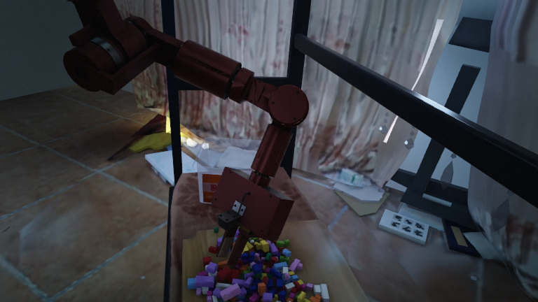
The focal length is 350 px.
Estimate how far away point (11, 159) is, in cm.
199.4
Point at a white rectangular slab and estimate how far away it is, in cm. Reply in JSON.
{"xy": [395, 222], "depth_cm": 158.6}
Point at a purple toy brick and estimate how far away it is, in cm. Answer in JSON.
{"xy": [200, 282], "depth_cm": 61.6}
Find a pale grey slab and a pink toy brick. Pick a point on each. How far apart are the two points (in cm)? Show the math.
Pale grey slab: pixel (369, 196), depth ≈ 177.0 cm
Pink toy brick: pixel (228, 293), depth ≈ 58.7 cm
Difference in the image plane ≈ 57.5 cm
Depth difference = 177.0 − 58.7 = 118.3 cm
Straight-line distance = √(difference in the image plane² + depth difference²) = √(57.5² + 118.3²) = 131.5 cm
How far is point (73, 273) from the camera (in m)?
1.27
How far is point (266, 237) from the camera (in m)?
0.57
